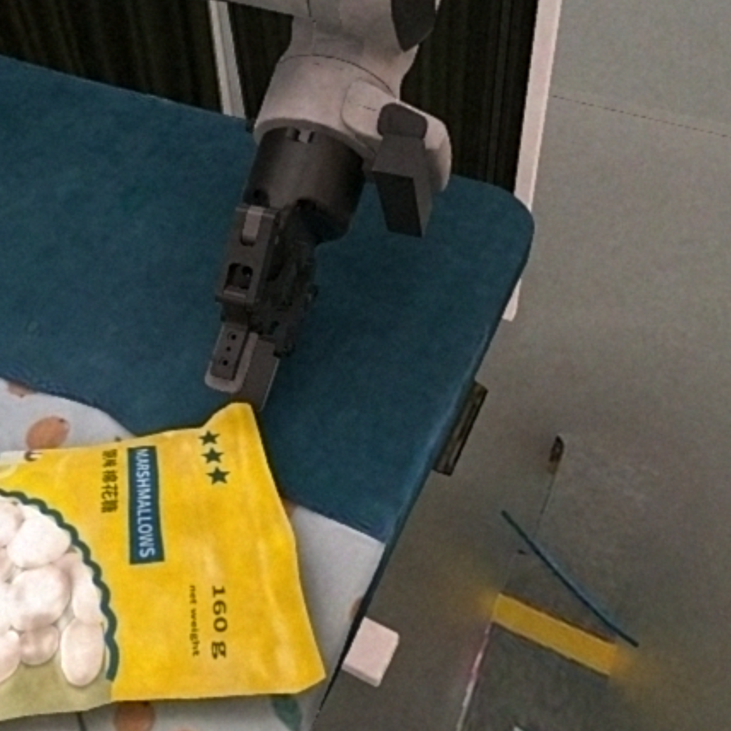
Q: Say whether the spot at pixel (x=451, y=291) is located less than 40 cm from the camera that shot this. Reply YES or NO.
A: NO
Q: What's the depth of the spot at pixel (x=444, y=400) in this frame? Measure in centimetres. Digits only.
A: 56
Q: Distance from the spot at pixel (x=313, y=489) to the spot at pixel (x=120, y=574)? Measure in centimetres. Digits only.
A: 13
Q: Is the distance from the camera to the spot at pixel (x=195, y=169) greater than the distance to the spot at pixel (x=313, y=489)? Reply YES or NO.
A: YES
Q: Could you check which is nearer to the camera, the spot at pixel (x=349, y=426) or the spot at pixel (x=120, y=574)?
A: spot at pixel (x=120, y=574)
